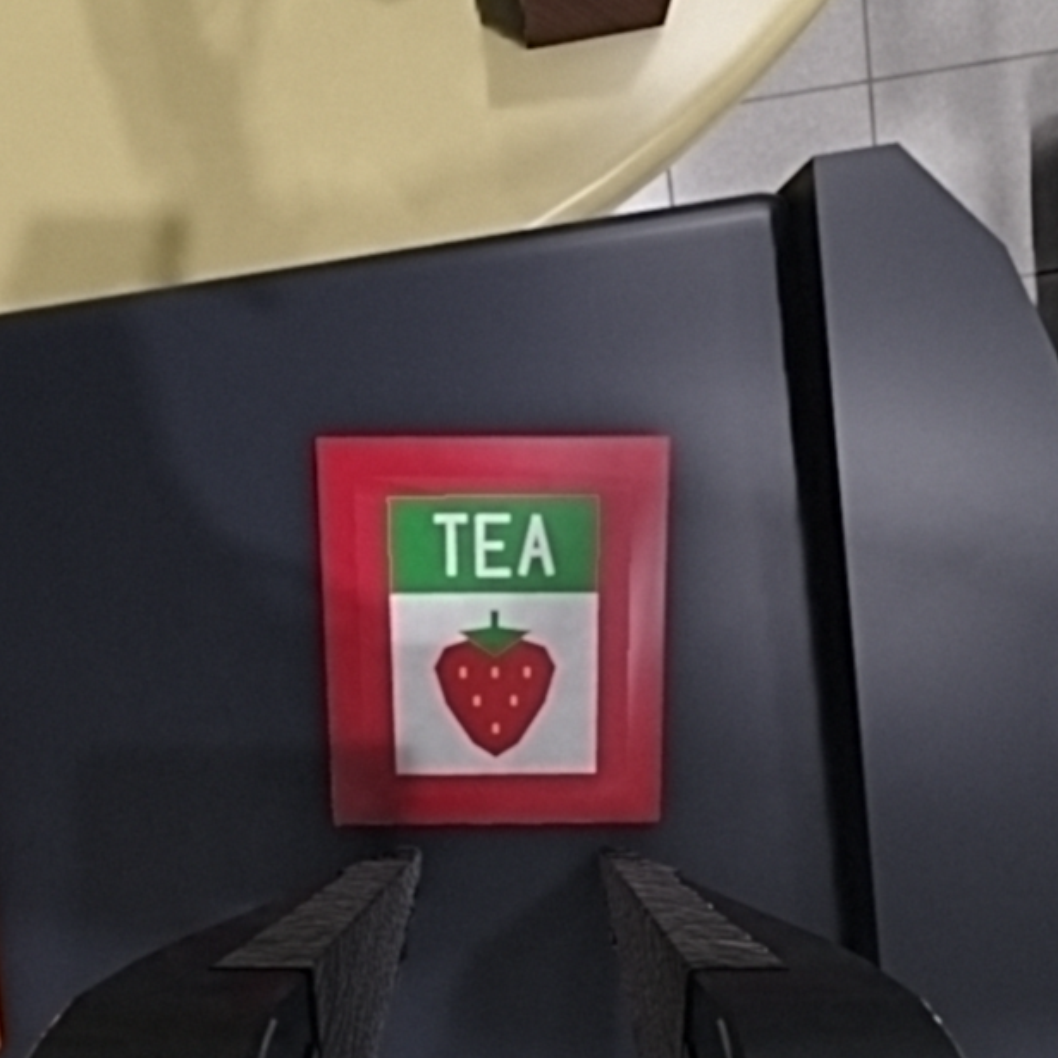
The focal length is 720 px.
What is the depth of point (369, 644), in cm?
13.5
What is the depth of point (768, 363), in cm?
13.3
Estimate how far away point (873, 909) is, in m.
0.141
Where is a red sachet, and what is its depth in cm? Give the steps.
Position in the image: (448, 675)
Edge pixels: (492, 437), (492, 822)
Span in pixels = 822 - 437 = 385 px
Actual span: about 7.4 cm
Distance = focal length * actual span / span in pixels = 720 * 7.4 / 385 = 13.8 cm
